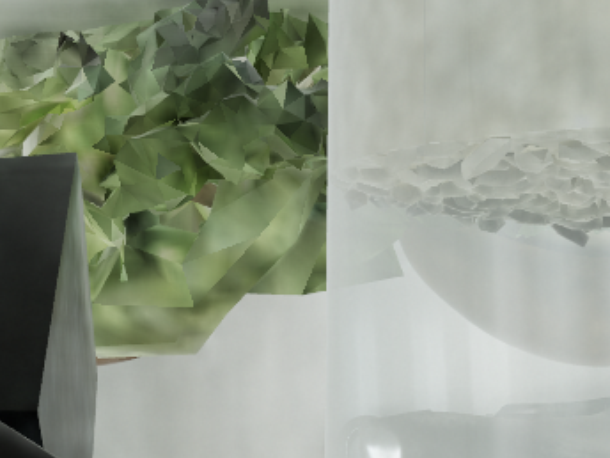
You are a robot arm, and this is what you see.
Q: For this photo, is the spot at pixel (48, 164) or the spot at pixel (275, 396) closer to the camera?
A: the spot at pixel (48, 164)
Q: What's the 3D distance the spot at pixel (61, 205) to the spot at pixel (48, 164)?
A: 0.7 centimetres
Q: Can you tell me whether the spot at pixel (206, 197) or the spot at pixel (270, 274) is closer to the camera?
A: the spot at pixel (270, 274)
Q: Which is farther from the spot the photo was taken from, the spot at pixel (183, 199) or the spot at pixel (61, 205)?
A: the spot at pixel (183, 199)
Q: What depth would a depth sensor at the camera report for the spot at pixel (208, 135)?
A: 20.9 centimetres
Q: Roughly how far is the spot at pixel (183, 199) from the spot at pixel (208, 135) in the actual scene?
A: 1.0 centimetres
